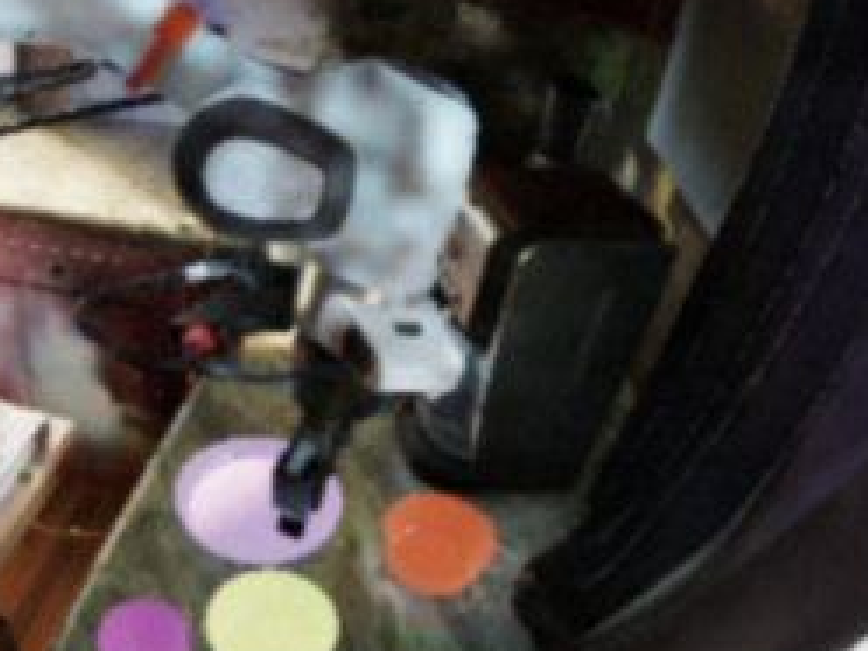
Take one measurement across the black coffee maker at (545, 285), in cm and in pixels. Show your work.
Physical size ≈ 40.1 cm
Edge pixels: (464, 492), (590, 171)
Apparent size = √((590 - 464)² + (492 - 171)²) = 345 px
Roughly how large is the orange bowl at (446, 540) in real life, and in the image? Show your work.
Physical size ≈ 11.8 cm
Edge pixels: (385, 544), (493, 544)
Apparent size = 493 - 385 = 108 px
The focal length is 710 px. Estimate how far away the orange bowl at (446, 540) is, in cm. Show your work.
Depth = focal length · physical size / apparent size = 710 · 11.8 / 108 = 77.6 cm
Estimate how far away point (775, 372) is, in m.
0.47
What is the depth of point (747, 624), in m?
0.39
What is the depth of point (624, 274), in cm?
65.8
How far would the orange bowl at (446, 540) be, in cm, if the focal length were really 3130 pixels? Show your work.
Depth = focal length · physical size / apparent size = 3130 · 11.8 / 108 = 342.0 cm
